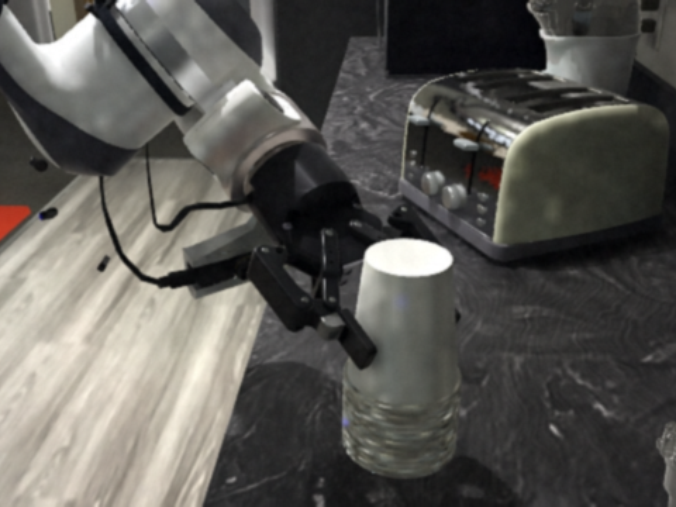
What's the length of the vector from point (x=233, y=24) to point (x=361, y=134)? Use cm.
Close to 91.4 cm.
How far into the scene is point (x=361, y=134), counting from the camera? Use cm.
Roughly 143.1 cm from the viewpoint.
Work out how far point (x=233, y=24) is from the camera's viewpoint. Use cm.
It's 52.7 cm away.
How far does point (x=379, y=369) lie from the point of view of this shot? Use cm.
Point (x=379, y=369) sits about 48.4 cm away.
Which is at less depth: point (x=410, y=193) or point (x=75, y=404)?
Point (x=410, y=193) is nearer.
Which would the camera see as farther away: point (x=661, y=482) or point (x=254, y=352)?
Point (x=254, y=352) lies farther out.
Between point (x=75, y=404) and point (x=254, y=352), what's the distance? Use cm.
I'd say 144.4 cm.
Length of the straight line joining point (x=661, y=482) and point (x=379, y=369)? Use cm.
Around 26.7 cm.
